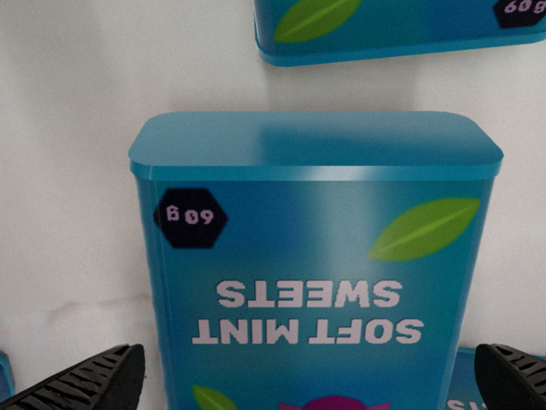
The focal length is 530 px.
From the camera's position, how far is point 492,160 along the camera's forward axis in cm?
11.6

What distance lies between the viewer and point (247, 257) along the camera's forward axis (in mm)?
126

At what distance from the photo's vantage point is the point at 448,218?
0.121m

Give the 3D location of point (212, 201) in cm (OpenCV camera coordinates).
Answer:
(-1.3, -0.1, 11.8)

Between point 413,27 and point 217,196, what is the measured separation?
2.78 inches

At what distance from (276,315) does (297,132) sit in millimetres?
46

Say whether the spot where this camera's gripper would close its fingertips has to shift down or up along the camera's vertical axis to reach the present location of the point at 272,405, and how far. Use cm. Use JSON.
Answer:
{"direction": "down", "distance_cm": 2.3}

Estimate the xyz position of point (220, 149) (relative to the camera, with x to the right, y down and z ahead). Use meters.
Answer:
(-0.012, -0.013, 0.121)

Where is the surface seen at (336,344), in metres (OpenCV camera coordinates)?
(0.017, 0.036, 0.139)

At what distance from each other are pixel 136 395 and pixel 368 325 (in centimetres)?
6.0

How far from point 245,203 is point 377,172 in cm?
3.0

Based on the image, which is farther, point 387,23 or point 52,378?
point 387,23

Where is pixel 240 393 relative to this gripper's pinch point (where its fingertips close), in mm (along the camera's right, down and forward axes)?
(-19, 19, -4)

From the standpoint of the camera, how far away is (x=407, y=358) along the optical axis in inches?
5.56

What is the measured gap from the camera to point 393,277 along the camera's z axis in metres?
0.129

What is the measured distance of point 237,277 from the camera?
5.06 inches

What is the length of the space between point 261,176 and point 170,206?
22 mm

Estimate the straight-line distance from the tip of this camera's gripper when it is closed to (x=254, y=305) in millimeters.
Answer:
25

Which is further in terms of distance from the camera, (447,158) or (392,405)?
(392,405)

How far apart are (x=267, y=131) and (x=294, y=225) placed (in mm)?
26

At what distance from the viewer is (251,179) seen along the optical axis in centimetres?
11.5

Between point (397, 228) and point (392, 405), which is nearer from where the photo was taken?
point (397, 228)

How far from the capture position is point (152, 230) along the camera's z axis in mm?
123

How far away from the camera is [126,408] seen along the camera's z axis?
122 mm

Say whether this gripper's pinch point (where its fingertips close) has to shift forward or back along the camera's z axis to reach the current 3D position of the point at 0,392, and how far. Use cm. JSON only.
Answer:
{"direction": "forward", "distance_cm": 8.8}
